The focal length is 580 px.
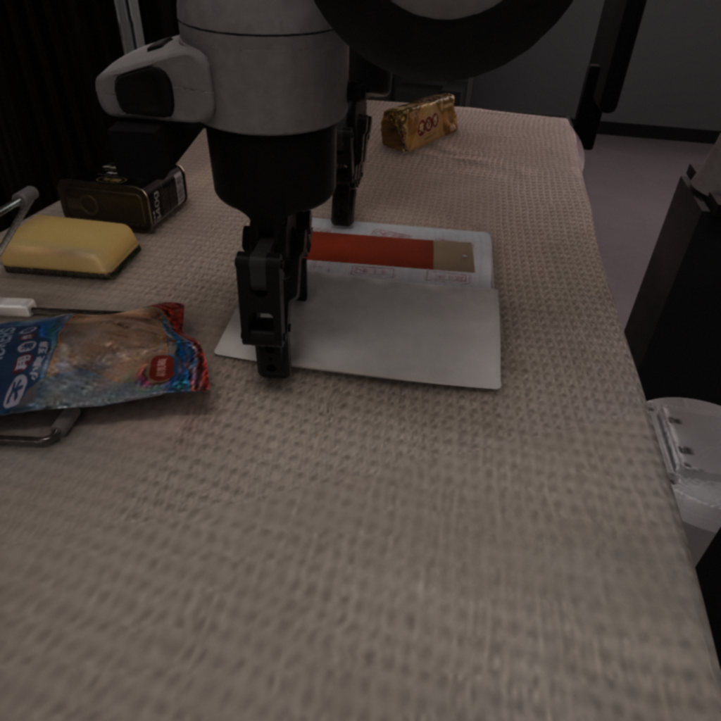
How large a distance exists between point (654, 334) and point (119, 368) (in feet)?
2.357

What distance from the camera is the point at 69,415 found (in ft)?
1.134

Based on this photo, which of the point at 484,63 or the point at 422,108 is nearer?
the point at 484,63

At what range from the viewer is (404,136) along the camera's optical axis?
2.715 ft

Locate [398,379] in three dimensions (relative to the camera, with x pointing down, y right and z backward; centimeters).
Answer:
(1.3, 2.6, -39.7)

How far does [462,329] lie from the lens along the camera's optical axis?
0.438 meters

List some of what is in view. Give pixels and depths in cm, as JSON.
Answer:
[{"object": "biscuit pack", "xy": [439, 114], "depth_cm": 89.3}, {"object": "notebook", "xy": [409, 345], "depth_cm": 42.6}, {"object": "yellow sponge", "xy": [39, 246], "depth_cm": 48.4}]

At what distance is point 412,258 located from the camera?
545 millimetres

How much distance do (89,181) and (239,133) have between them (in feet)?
1.098

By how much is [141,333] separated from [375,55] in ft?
0.804

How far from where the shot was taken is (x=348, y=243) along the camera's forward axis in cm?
56.6

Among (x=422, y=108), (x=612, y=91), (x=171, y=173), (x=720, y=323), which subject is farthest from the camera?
(x=612, y=91)

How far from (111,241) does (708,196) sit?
2.268 ft

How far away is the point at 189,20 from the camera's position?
27.4cm

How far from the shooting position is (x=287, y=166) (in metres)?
0.314

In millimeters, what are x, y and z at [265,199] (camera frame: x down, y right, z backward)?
(-91, -54, -325)

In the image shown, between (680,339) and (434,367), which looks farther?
(680,339)

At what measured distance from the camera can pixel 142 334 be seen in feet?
1.242
